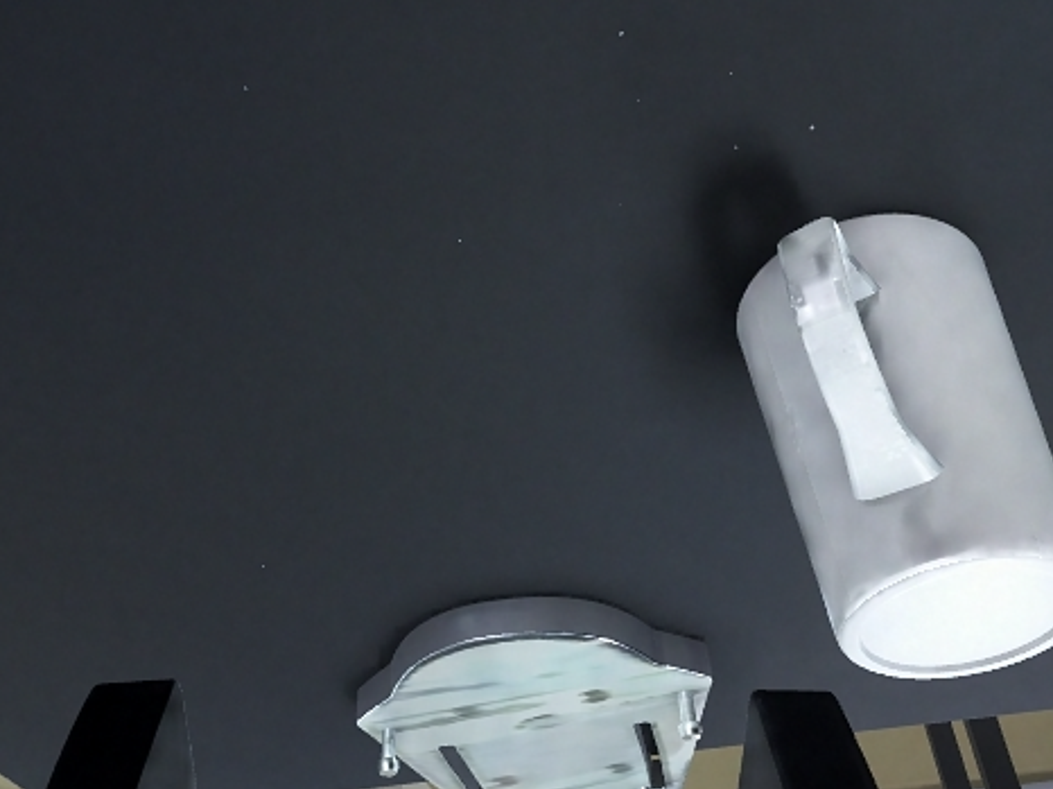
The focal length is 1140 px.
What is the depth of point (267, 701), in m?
0.632
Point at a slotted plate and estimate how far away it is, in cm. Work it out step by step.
Position in the image: (495, 690)
Opposite edges: (357, 721), (700, 721)
Size in the image = 700 - 357 = 343 px
Physical size ≈ 17.9 cm
Depth = focal length * physical size / size in the image = 1140 * 17.9 / 343 = 59.5 cm
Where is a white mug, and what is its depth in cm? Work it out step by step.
Position in the image: (823, 344)
Opposite edges: (837, 224), (986, 671)
Size in the image = sqrt((986 - 837)^2 + (671 - 224)^2) = 471 px
Physical size ≈ 14.0 cm
Depth = focal length * physical size / size in the image = 1140 * 14.0 / 471 = 33.9 cm
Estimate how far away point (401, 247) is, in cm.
37.4
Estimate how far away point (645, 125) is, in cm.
33.8
